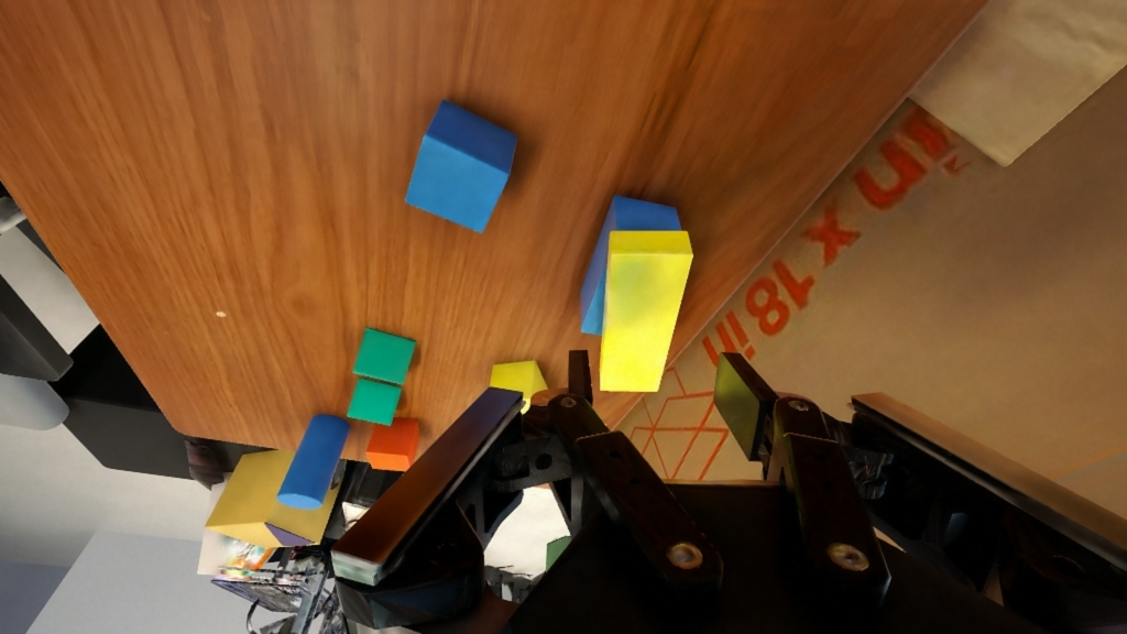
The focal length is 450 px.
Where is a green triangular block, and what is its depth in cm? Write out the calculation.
Location: (393, 358)
Edge pixels: (359, 349), (409, 363)
Apparent span = √((409 − 359)² + (363 − 349)²) = 52 px
Actual span ≈ 2.9 cm
Depth = focal length × actual span ÷ apparent span = 450 × 2.9 ÷ 52 = 25.1 cm
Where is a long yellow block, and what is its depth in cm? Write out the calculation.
Location: (641, 318)
Edge pixels: (604, 308), (677, 313)
Apparent span = √((677 − 604)² + (313 − 308)²) = 73 px
Actual span ≈ 3.0 cm
Depth = focal length × actual span ÷ apparent span = 450 × 3.0 ÷ 73 = 18.5 cm
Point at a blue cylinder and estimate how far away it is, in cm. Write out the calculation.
Location: (308, 466)
Edge pixels: (295, 453), (334, 471)
Apparent span = √((334 − 295)² + (471 − 453)²) = 43 px
Actual span ≈ 3.0 cm
Depth = focal length × actual span ÷ apparent span = 450 × 3.0 ÷ 43 = 31.4 cm
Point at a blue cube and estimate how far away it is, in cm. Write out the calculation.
Location: (459, 195)
Edge pixels: (439, 215), (483, 118)
Apparent span = √((483 − 439)² + (215 − 118)²) = 107 px
Actual span ≈ 4.0 cm
Depth = focal length × actual span ÷ apparent span = 450 × 4.0 ÷ 107 = 16.8 cm
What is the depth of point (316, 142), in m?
0.177
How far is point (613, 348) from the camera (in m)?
0.199
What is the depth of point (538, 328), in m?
0.259
